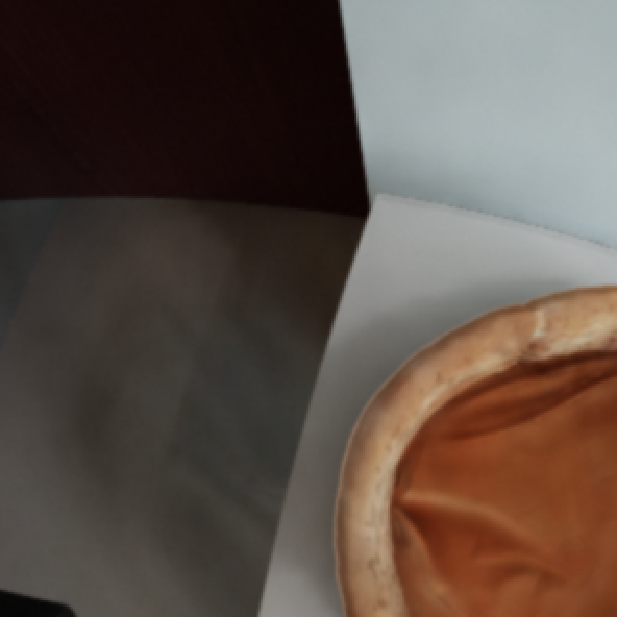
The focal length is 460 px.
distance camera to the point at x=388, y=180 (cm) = 28.2
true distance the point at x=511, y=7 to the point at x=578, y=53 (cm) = 3.3
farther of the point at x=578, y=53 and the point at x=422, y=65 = point at x=422, y=65
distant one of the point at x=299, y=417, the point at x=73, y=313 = point at x=73, y=313
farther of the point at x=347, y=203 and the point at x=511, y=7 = point at x=347, y=203
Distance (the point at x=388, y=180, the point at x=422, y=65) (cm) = 9.5
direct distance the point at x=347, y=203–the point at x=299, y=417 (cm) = 53.4
